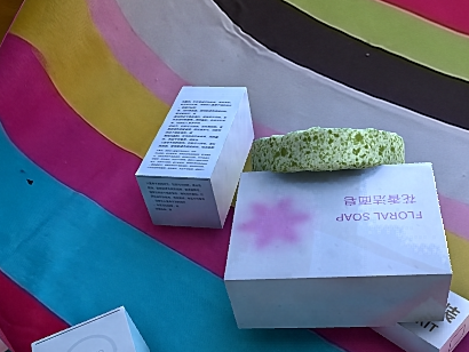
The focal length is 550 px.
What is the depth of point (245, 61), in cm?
39.6
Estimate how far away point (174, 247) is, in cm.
30.1
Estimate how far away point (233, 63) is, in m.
0.394
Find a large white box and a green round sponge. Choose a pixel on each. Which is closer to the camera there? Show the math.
Large white box: at (360, 262), depth ≈ 21.5 cm
Green round sponge: at (341, 153), depth ≈ 24.4 cm
Compare the depths: 21.5 < 24.4
Answer: large white box
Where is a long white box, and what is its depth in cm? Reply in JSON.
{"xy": [191, 156], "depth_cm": 29.2}
